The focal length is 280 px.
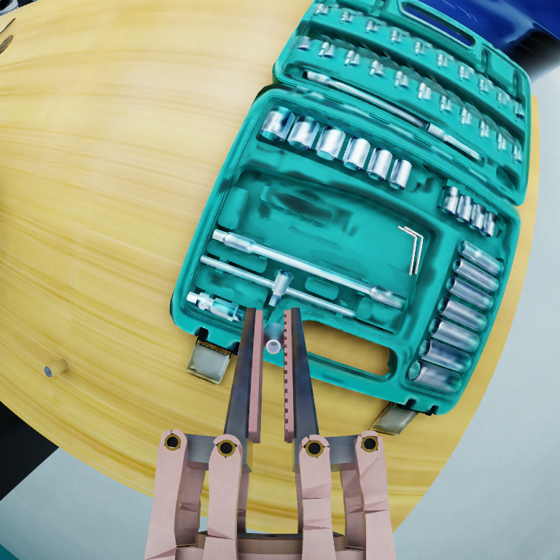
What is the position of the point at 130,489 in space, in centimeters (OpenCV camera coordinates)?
(-81.3, 113.8, 109.2)

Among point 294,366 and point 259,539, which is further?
point 294,366

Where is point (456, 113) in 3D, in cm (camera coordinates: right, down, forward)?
(15.3, -14.5, 18.4)

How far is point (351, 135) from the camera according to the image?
194 mm

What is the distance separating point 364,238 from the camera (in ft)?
0.670

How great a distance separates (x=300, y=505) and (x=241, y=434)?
0.039 m

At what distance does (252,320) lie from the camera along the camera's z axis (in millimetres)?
124

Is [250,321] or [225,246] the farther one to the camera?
[225,246]

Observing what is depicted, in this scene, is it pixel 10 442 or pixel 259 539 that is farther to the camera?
pixel 10 442

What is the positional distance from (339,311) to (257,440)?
0.372 feet

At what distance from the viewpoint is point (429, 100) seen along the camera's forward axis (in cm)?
18.3

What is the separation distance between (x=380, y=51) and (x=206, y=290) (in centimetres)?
25.6

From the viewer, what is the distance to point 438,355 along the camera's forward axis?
189 mm

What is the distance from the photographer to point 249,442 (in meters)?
0.091

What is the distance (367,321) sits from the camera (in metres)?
0.199

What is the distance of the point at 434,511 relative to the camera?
1.117 meters

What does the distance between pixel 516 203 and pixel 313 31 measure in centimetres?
24.2
